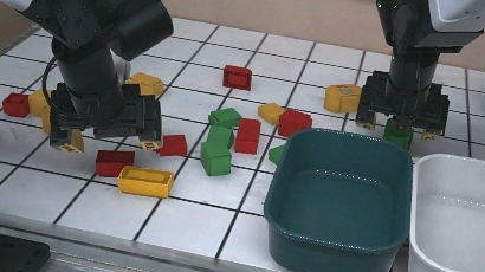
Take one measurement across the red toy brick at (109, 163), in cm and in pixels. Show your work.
Real size ≈ 4.8 cm
Edges: (96, 163), (133, 163)
Size in pixels = 133 − 96 = 37 px
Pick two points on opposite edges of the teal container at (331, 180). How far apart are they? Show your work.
Real size ≈ 16.5 cm
Edges: (267, 192), (410, 219)
Size in pixels = √((410 − 267)² + (219 − 192)²) = 146 px
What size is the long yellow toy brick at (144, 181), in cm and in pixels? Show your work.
Real size ≈ 6.8 cm
Edges: (118, 178), (172, 186)
Size in pixels = √((172 − 118)² + (186 − 178)²) = 55 px
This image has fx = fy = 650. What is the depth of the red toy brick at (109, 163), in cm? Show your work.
Distance from the camera = focal length × real size / size in pixels = 650 × 4.8 / 37 = 84.3 cm
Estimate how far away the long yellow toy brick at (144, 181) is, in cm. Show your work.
Distance from the camera = focal length × real size / size in pixels = 650 × 6.8 / 55 = 80.4 cm
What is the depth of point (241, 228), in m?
0.80
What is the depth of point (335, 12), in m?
1.26
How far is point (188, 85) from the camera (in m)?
1.09
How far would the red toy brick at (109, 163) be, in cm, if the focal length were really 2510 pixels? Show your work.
Distance from the camera = focal length × real size / size in pixels = 2510 × 4.8 / 37 = 325.6 cm
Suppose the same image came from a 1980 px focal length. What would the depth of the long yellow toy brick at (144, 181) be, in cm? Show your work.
Distance from the camera = focal length × real size / size in pixels = 1980 × 6.8 / 55 = 244.8 cm
